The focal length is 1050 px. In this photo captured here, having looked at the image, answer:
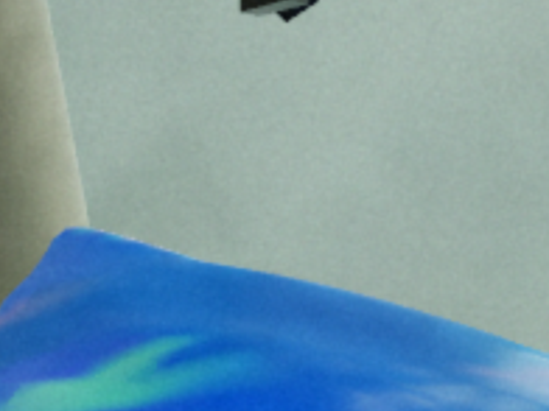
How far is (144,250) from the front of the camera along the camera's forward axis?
15.2cm

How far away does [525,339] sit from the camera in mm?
348

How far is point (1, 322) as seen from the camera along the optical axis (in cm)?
14.3

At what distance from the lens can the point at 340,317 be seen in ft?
0.437

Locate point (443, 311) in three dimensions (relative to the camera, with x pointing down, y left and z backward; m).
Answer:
(0.036, -0.058, -0.360)

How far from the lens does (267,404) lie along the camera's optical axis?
11.6 centimetres

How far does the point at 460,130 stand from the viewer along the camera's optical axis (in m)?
0.438

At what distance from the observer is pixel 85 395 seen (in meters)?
0.121

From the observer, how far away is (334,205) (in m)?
0.405

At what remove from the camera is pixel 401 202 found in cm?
40.4
